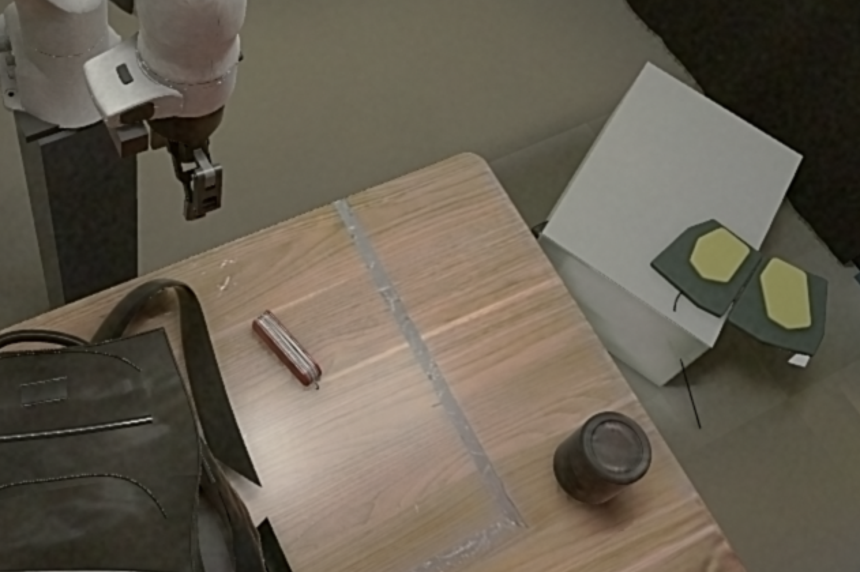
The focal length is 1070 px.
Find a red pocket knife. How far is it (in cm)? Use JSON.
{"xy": [278, 346], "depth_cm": 129.8}
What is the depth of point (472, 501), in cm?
125.3
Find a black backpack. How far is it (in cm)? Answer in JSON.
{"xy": [74, 545], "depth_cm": 105.6}
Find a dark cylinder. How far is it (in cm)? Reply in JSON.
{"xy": [597, 444], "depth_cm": 120.1}
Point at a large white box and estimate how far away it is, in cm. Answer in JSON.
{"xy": [697, 196], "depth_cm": 226.4}
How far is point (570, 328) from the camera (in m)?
1.38
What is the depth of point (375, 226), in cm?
142.8
